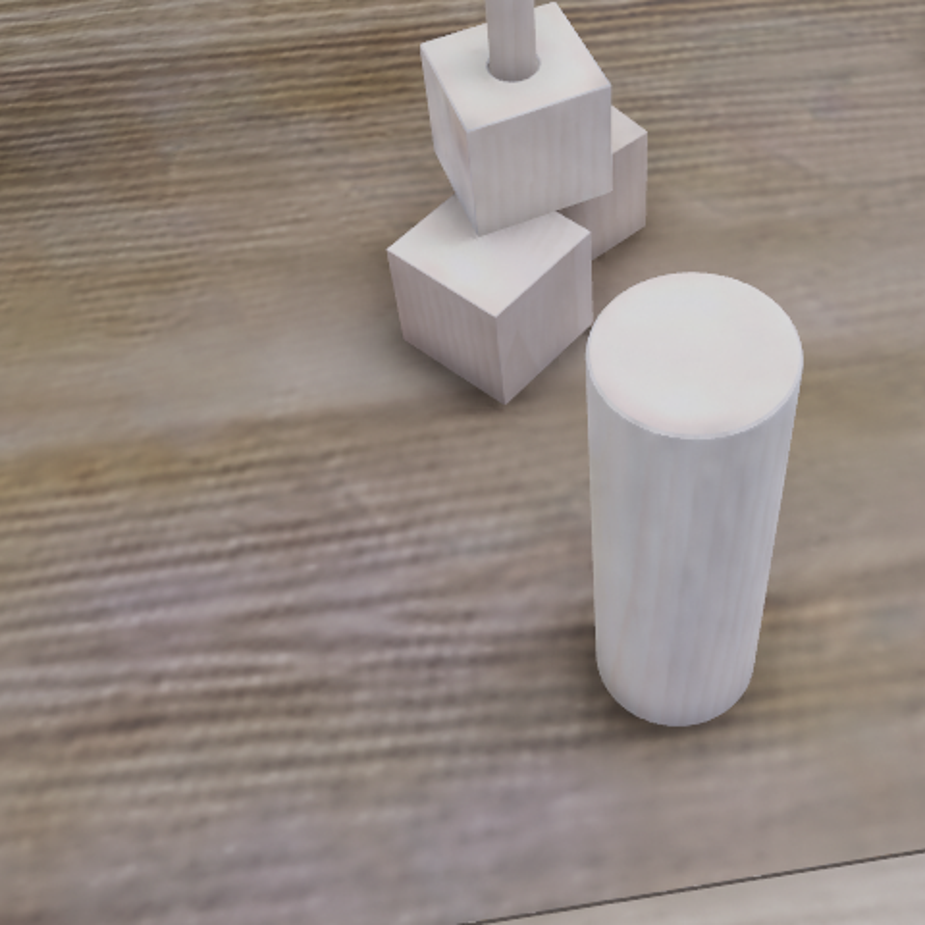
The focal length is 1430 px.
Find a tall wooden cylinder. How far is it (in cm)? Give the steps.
Pixel: (690, 615)
Opposite edges: (589, 499), (781, 499)
Size in the image = 781 - 589 = 192 px
Actual size ≈ 2.9 cm
Depth = focal length × actual size / size in the image = 1430 × 2.9 / 192 = 21.6 cm
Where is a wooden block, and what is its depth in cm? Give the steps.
Pixel: (471, 315)
Opposite edges: (421, 350), (564, 216)
Size in the image = √((564 - 421)² + (350 - 216)²) = 196 px
Actual size ≈ 4.3 cm
Depth = focal length × actual size / size in the image = 1430 × 4.3 / 196 = 31.4 cm
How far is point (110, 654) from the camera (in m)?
0.274
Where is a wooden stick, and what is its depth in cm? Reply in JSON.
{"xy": [509, 56], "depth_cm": 27.2}
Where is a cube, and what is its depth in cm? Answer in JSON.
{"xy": [552, 155], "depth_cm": 28.2}
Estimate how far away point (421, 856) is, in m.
0.249
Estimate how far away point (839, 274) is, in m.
0.320
